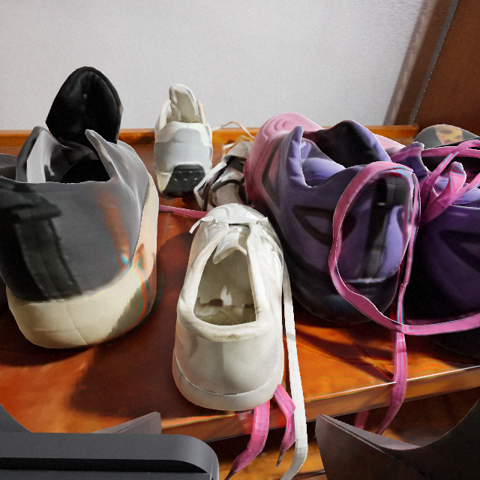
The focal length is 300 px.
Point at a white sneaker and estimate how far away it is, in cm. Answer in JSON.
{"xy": [224, 304], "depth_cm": 20.3}
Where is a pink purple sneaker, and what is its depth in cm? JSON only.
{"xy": [322, 214], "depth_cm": 20.3}
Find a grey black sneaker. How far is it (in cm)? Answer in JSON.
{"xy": [60, 225], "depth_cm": 15.5}
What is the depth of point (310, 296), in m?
0.216
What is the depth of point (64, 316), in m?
0.176
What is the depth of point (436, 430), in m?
0.297
